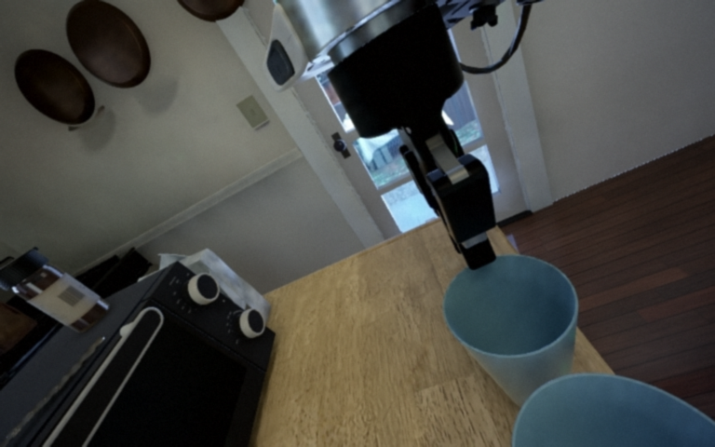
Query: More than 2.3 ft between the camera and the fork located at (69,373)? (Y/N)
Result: N
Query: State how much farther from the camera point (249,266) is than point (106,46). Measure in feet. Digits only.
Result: 2.2
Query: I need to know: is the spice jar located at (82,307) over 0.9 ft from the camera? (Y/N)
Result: Y
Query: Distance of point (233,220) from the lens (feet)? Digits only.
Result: 5.5
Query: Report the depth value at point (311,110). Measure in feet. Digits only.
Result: 4.5
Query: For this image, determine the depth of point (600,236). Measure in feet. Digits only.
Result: 4.5
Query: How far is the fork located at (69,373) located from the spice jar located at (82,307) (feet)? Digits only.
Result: 0.3
